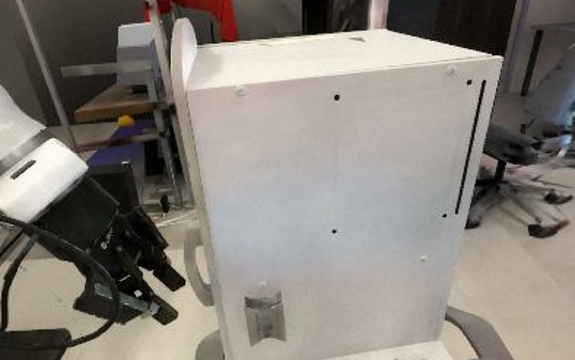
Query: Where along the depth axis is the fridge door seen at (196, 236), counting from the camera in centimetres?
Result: 40.2 cm, roughly.
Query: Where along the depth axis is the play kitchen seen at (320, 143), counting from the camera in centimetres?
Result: 34.2 cm, roughly.
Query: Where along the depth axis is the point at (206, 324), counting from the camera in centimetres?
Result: 162.6 cm, roughly.
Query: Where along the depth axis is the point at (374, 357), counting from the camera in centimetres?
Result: 49.3 cm, roughly.
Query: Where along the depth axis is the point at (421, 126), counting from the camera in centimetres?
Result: 35.2 cm, roughly.
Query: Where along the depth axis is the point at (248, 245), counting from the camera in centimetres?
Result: 38.5 cm, roughly.
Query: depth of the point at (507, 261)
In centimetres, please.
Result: The point at (507, 261) sits about 189.1 cm away.
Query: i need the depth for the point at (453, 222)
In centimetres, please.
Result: That's 41.8 cm.
